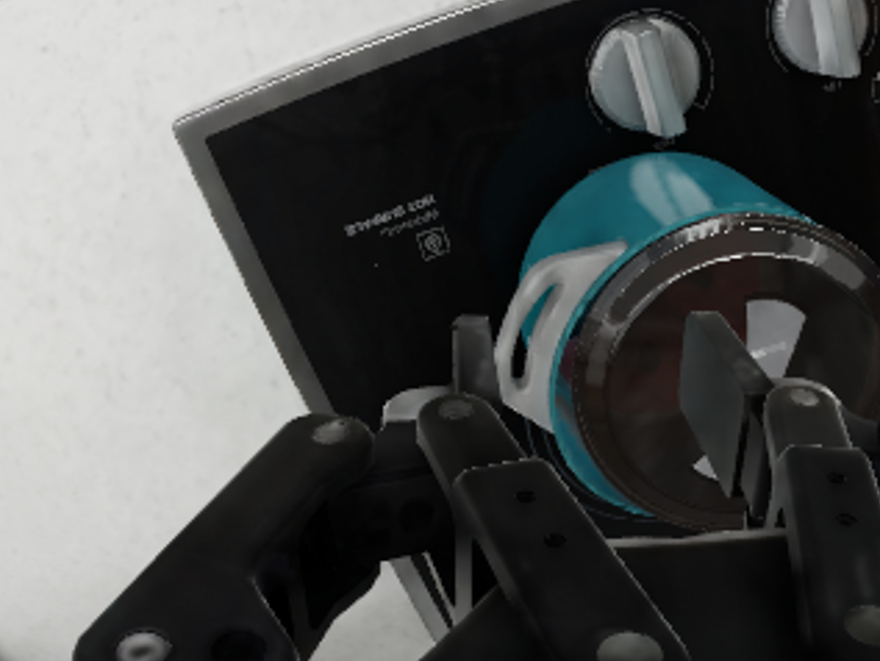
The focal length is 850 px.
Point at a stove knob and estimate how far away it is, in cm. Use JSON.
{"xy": [659, 81], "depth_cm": 27.8}
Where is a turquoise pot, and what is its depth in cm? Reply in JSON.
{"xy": [623, 206], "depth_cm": 26.2}
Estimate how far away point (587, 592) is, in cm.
8.1
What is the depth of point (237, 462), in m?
0.355
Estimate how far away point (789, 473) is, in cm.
10.1
